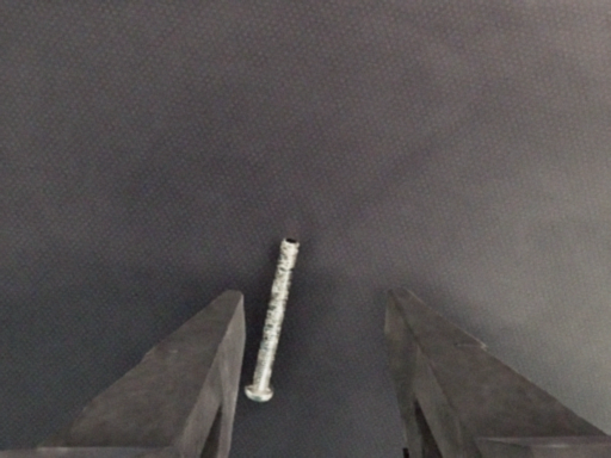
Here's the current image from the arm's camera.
Query: Looking at this photo, what's the depth of the silver screw at (x=261, y=389), in centimetres? Leave out the unit.
Result: 17.3
Query: Estimate the real-world distance between the spot at (x=201, y=119) and the silver screw at (x=261, y=389). Use centimetres. Leave out the unit.
Result: 6.7
Query: For my depth test, please say which of the spot at (x=454, y=408) and the spot at (x=294, y=210) is the farther object.
Result: spot at (x=294, y=210)
Query: Using depth, how far is the spot at (x=261, y=259) from the spot at (x=334, y=445), in centimetres? Leave out the unit.
Result: 5.9
Query: Which is the far one, the spot at (x=284, y=91) or the spot at (x=334, y=445)?
Result: spot at (x=334, y=445)
Query: What's the depth to the spot at (x=201, y=119), in centimetres? Leave out the unit.
Result: 14.9
Query: Give the depth of the spot at (x=261, y=259) relative to the camera. Use centimetres. Leave out the unit.
Result: 16.4
